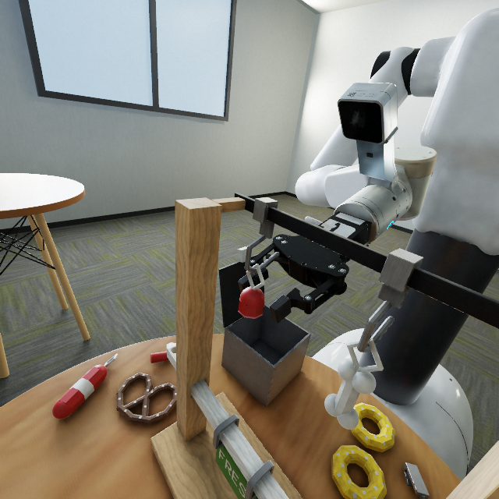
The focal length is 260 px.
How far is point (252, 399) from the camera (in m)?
0.352
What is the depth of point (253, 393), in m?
0.355
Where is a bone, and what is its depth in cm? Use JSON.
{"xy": [348, 417], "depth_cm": 16.9}
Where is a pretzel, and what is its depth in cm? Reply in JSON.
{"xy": [127, 412], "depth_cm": 31.1}
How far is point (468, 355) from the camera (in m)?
1.585
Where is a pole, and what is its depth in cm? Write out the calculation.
Location: (244, 461)
Edge pixels: (232, 457), (250, 445)
Size in pixels = sqrt((250 - 232)^2 + (457 - 445)^2) = 22 px
Physical size ≈ 1.8 cm
Distance = focal length * physical size / size in pixels = 260 * 1.8 / 22 = 21.3 cm
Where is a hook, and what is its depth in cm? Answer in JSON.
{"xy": [401, 263], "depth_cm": 12.3}
